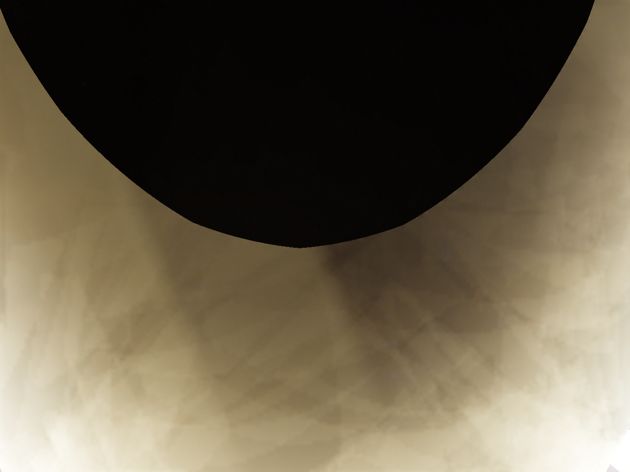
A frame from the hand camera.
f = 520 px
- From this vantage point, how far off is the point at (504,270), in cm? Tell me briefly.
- The point at (504,270) sits 2.0 cm from the camera.
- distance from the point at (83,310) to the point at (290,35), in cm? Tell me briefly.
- The point at (290,35) lies at a distance from the point at (83,310) of about 7.3 cm.
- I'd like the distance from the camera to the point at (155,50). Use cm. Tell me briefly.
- The distance from the camera to the point at (155,50) is 7.8 cm.
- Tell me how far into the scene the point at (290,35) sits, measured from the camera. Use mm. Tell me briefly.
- Looking through the camera, the point at (290,35) is about 84 mm away.
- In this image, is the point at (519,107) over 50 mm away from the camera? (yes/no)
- Yes.
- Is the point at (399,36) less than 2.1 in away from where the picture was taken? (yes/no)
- No.
